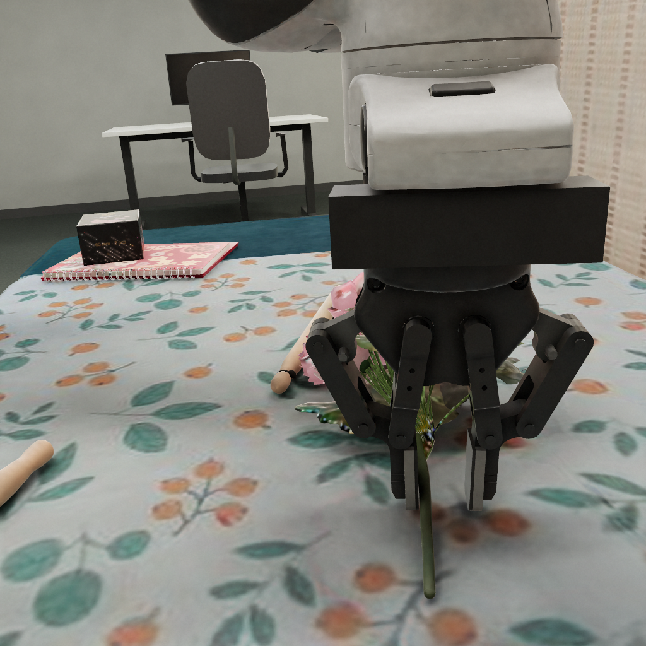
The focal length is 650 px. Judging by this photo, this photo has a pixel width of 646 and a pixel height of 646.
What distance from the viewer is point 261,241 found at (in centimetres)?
98.1

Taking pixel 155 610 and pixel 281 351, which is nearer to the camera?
pixel 155 610

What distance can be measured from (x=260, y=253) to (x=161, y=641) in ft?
2.208

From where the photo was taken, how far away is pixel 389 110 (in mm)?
212

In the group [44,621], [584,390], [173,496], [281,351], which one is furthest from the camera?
[281,351]

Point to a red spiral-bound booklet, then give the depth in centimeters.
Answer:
[171, 260], 84.5 centimeters

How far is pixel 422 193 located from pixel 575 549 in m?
0.201

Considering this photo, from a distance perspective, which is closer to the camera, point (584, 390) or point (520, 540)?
point (520, 540)

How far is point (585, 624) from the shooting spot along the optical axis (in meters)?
0.271

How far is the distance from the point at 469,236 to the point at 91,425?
33.6 cm

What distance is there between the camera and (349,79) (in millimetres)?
260

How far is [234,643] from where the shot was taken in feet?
0.890

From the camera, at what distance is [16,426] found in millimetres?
463

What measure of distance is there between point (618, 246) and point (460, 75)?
790 mm

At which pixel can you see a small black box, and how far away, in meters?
(101,246), 0.839 meters

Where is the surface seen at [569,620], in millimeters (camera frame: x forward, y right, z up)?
(273, 103, -124)

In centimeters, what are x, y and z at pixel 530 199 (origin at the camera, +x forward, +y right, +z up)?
(21.2, 6.7, 4.0)

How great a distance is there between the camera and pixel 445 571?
304 mm

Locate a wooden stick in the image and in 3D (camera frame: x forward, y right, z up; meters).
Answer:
(17, 470), at (0.382, -0.178, -0.086)

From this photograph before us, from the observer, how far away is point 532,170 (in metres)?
0.200
